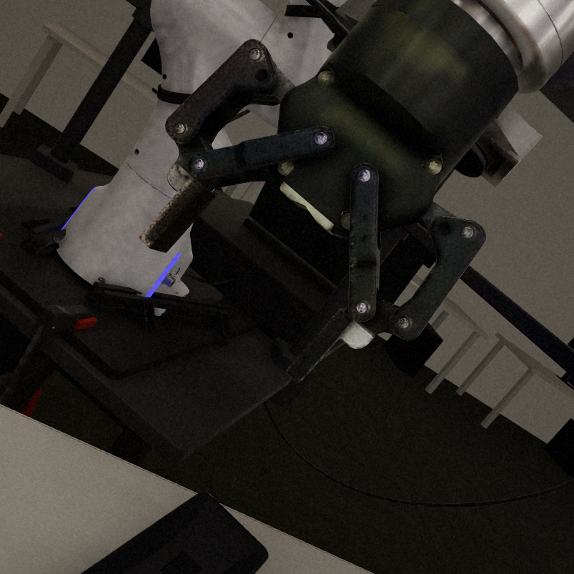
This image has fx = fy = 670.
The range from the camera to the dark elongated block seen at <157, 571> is 27.5cm.
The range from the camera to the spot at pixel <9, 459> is 32.0cm.
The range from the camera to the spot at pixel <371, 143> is 29.6cm.
